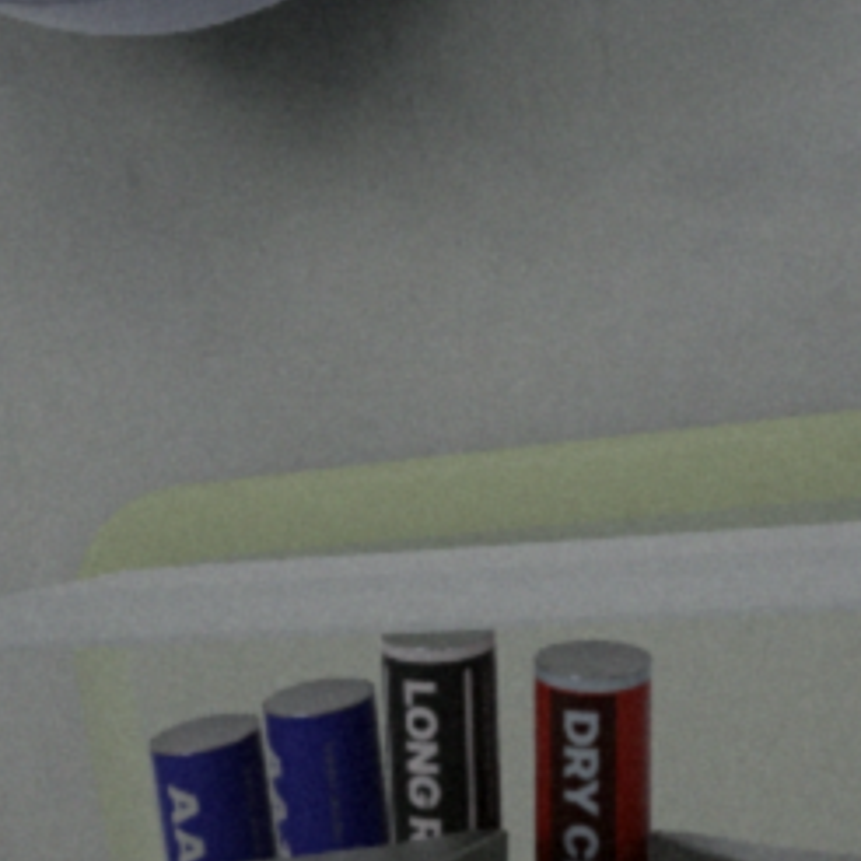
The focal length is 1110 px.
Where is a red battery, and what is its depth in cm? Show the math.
Location: (593, 792)
Edge pixels: (536, 791), (650, 791)
Apparent size = 650 − 536 = 114 px
True size ≈ 1.3 cm
Distance from the camera = focal length × true size / apparent size = 1110 × 1.3 / 114 = 12.7 cm
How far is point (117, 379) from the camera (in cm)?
15.6
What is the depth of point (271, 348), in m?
0.149
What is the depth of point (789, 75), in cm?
12.9
